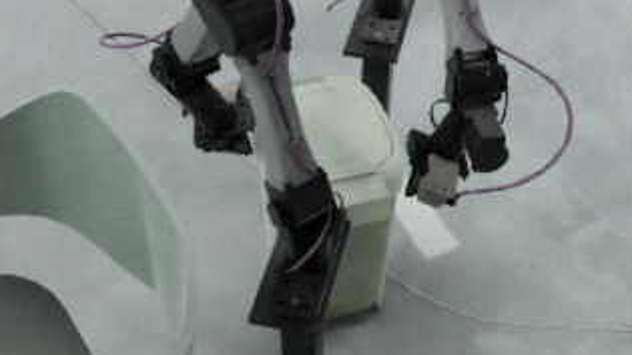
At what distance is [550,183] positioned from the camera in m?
2.078

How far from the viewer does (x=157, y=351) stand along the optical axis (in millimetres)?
1787

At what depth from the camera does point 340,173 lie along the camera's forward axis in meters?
1.531

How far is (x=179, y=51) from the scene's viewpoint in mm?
1394

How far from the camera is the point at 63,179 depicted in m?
1.283

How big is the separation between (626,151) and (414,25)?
657mm

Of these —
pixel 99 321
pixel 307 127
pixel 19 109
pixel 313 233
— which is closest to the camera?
pixel 19 109

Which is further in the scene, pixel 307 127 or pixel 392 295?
pixel 392 295

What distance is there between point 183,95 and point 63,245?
0.630m

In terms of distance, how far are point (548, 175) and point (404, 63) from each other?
491 millimetres

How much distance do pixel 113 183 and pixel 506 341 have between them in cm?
91.1

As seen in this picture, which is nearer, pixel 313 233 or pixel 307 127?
pixel 313 233

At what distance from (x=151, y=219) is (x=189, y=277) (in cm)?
13.9

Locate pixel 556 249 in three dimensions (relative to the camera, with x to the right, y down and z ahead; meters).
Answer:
(0.498, 0.150, 1.947)

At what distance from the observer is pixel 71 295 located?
1.875 metres

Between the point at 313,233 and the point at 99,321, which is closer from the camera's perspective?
the point at 313,233

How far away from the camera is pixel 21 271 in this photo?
1.916 metres

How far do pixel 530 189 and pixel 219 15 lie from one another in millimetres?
1083

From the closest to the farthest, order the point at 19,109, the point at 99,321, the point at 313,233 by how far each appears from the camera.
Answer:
1. the point at 19,109
2. the point at 313,233
3. the point at 99,321

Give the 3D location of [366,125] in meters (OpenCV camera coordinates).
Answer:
(0.085, -0.088, 1.602)

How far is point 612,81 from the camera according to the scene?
2.320 metres

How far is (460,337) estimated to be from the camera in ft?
5.908

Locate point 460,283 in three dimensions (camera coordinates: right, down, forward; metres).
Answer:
(0.287, 0.211, 1.889)
